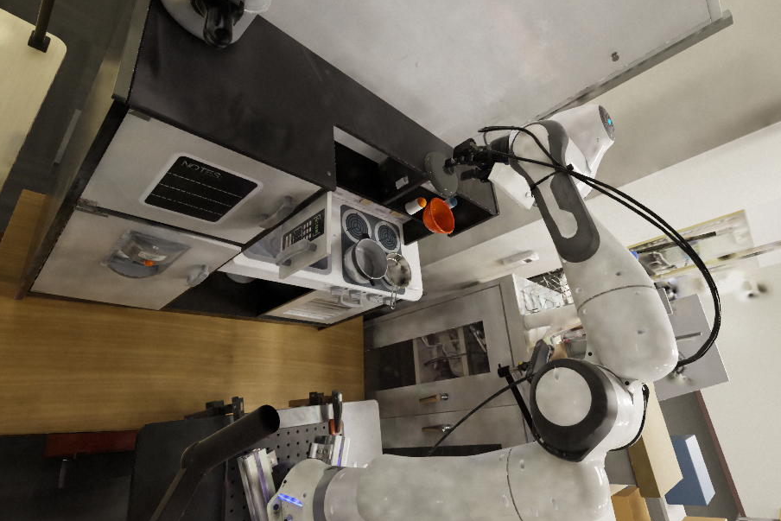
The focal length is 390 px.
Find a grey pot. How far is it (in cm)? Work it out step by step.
Pixel: (374, 263)
Endpoints: (350, 246), (381, 277)
Size in pixels = √((381 − 350)² + (277 − 246)²) = 44 px
Physical size ≈ 12.9 cm
Distance from the camera = focal length × physical size ÷ size in pixels = 390 × 12.9 ÷ 44 = 114.3 cm
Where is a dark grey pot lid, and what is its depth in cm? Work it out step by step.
Pixel: (447, 188)
Endpoints: (425, 154), (455, 191)
Size in pixels = √((455 − 425)² + (191 − 154)²) = 48 px
Physical size ≈ 11.5 cm
Distance from the camera = focal length × physical size ÷ size in pixels = 390 × 11.5 ÷ 48 = 93.4 cm
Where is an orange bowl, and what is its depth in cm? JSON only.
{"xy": [436, 219], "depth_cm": 117.4}
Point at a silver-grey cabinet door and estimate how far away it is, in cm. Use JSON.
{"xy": [111, 251], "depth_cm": 78.7}
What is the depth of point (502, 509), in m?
0.52
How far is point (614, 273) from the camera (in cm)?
53.8
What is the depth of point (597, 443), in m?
0.46
